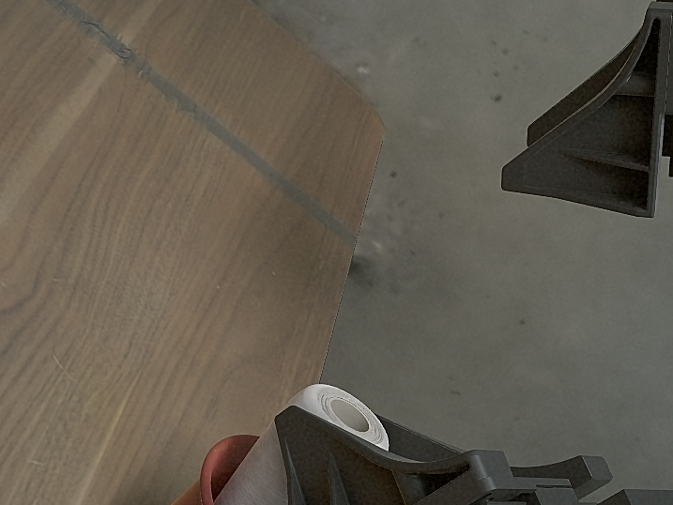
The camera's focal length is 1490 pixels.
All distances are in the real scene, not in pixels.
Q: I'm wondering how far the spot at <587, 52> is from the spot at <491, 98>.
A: 0.09m or so.
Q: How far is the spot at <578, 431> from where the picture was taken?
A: I'd estimate 1.38m.
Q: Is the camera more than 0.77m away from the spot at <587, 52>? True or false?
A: True
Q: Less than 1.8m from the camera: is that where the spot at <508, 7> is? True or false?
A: True
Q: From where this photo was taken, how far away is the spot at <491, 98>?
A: Close to 1.24m.
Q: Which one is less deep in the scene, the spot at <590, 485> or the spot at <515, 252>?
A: The spot at <590, 485> is the nearer one.
